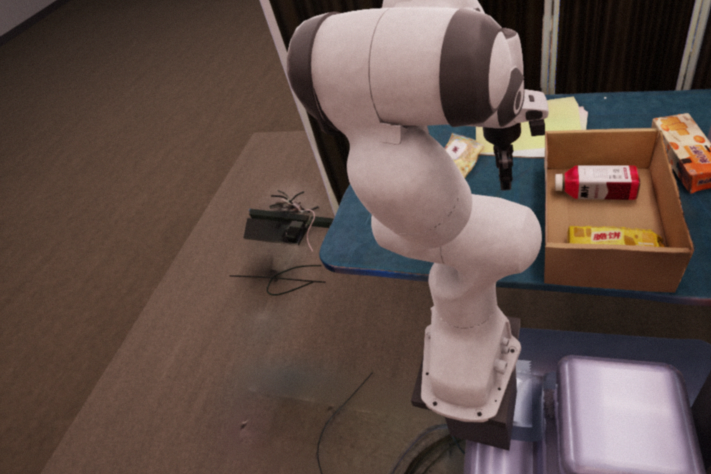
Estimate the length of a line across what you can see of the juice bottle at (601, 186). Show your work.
Actual span ≈ 8.0 cm
Edge pixels: (601, 165), (601, 199)
Span in pixels = 199 - 165 = 34 px
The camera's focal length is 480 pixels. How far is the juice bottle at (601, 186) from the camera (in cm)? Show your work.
Depth = focal length × actual span / span in pixels = 480 × 8.0 / 34 = 112.9 cm
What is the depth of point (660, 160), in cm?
109.9
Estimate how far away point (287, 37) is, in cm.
155.1
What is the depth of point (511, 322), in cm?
95.3
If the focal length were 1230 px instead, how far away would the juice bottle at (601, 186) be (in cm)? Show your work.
Depth = focal length × actual span / span in pixels = 1230 × 8.0 / 34 = 289.4 cm
